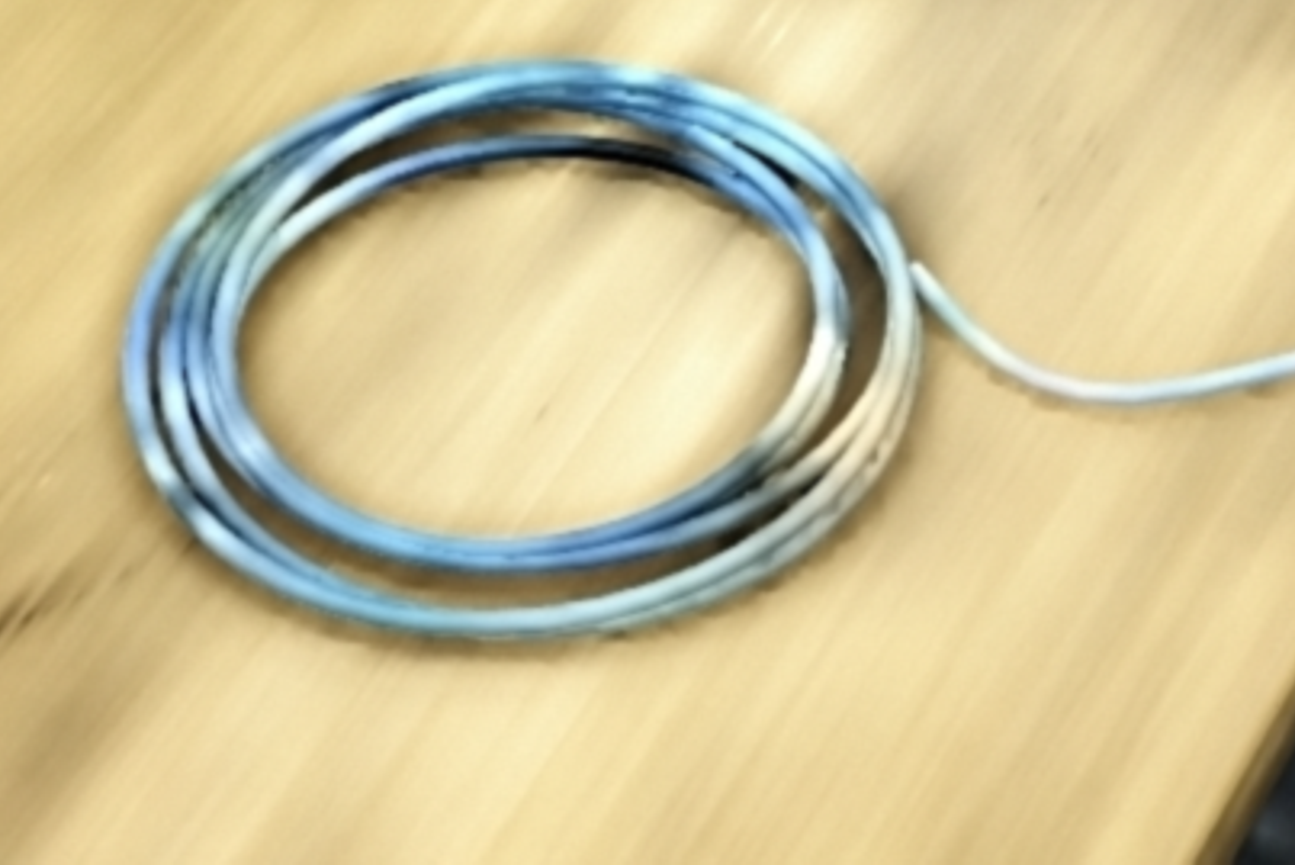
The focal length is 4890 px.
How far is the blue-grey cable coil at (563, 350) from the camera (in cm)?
98.4
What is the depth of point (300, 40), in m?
1.060
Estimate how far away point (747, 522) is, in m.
0.976
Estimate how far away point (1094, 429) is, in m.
0.996
